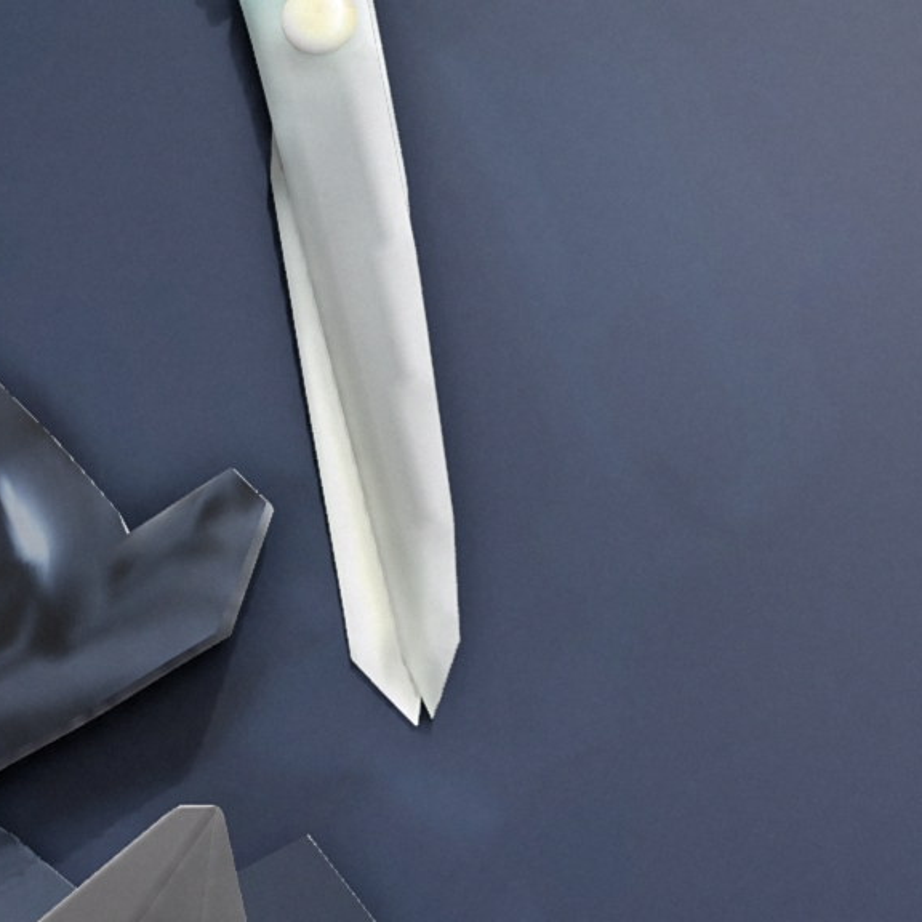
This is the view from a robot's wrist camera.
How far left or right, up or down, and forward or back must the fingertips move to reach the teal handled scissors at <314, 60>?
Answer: left: 5.2 cm; up: 0.0 cm; forward: 17.9 cm
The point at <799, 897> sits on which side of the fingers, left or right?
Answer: right
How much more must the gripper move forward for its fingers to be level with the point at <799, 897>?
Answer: around 9.7 cm
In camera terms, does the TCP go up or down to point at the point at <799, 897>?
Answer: down
